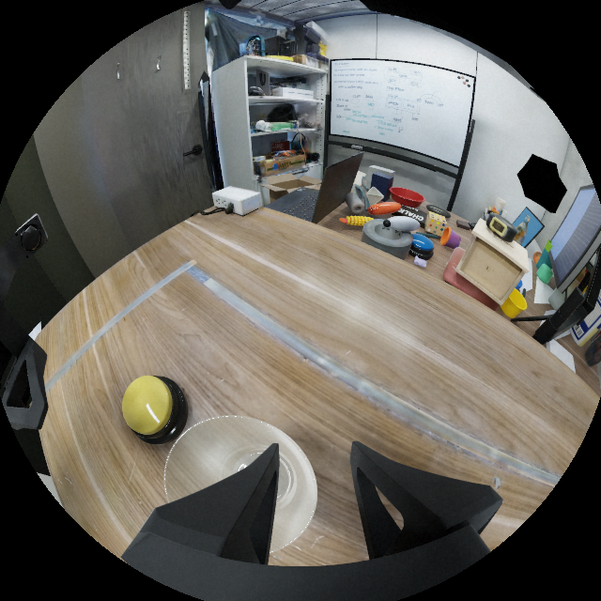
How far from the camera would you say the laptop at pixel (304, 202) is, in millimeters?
718 mm
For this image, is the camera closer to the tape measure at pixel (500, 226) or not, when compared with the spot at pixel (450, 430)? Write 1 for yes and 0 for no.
0
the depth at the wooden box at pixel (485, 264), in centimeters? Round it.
34 cm
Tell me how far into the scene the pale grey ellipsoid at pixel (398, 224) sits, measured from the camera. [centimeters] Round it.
49 cm
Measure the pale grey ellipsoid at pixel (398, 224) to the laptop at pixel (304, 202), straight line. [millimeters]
360 mm
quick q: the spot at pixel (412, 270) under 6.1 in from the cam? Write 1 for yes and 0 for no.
0
